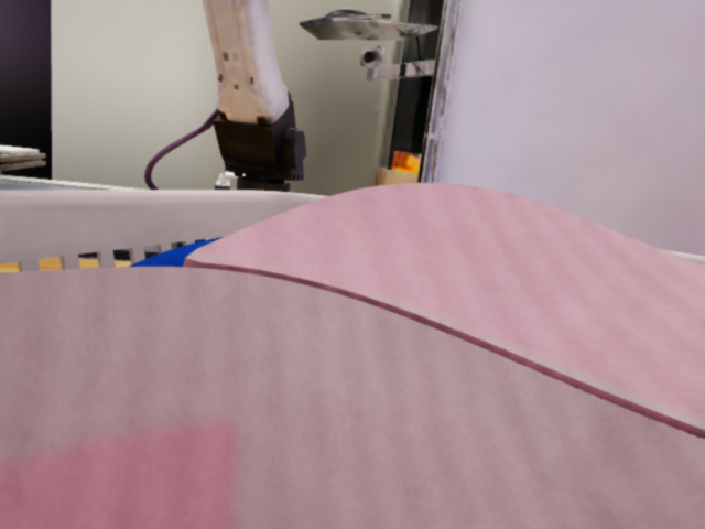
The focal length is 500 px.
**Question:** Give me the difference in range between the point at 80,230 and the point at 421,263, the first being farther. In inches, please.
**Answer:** It's 1.0 in farther away.

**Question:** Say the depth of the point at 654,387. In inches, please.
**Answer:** 3.6 in, roughly.

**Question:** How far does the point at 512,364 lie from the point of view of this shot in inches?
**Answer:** 3.7 in from the camera.

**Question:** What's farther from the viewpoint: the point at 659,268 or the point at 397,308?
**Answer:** I think the point at 659,268.

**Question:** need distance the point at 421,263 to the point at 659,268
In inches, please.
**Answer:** 2.8 in or so.

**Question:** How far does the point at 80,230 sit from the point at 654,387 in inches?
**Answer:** They're about 5.4 in apart.

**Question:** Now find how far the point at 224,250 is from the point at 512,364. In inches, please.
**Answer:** About 2.3 in, straight-line.

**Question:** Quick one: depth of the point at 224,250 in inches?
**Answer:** Maybe 3.6 in.

